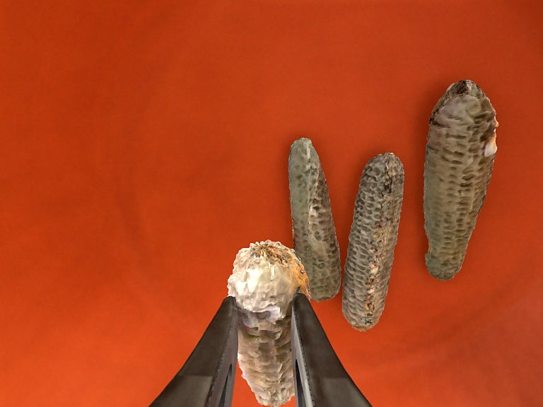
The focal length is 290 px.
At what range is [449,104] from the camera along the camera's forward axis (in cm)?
14.0

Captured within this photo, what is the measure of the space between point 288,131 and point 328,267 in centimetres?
8.7

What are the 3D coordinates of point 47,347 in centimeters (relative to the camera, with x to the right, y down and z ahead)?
(-12.4, 8.0, 15.9)

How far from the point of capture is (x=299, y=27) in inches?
5.93

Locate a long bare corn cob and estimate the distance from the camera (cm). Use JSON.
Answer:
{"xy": [447, 192], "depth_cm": 15.7}

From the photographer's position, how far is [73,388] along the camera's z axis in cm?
16.7

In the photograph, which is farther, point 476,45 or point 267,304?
point 476,45

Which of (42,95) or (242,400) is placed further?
(242,400)

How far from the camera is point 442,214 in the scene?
166mm

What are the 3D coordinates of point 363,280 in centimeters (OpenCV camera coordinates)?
(5.8, 4.9, 18.2)

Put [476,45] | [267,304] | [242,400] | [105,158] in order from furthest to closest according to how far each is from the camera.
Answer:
[242,400] > [105,158] > [476,45] > [267,304]

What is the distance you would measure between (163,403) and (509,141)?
20.9 cm

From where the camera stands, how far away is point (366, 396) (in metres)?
0.235

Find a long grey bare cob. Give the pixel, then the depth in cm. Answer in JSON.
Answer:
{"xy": [370, 276], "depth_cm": 18.0}

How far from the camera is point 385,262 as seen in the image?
0.582ft

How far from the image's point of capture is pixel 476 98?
0.438 ft

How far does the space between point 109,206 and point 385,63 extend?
0.189 metres

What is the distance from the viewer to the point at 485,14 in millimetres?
144

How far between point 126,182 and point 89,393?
12.9 cm
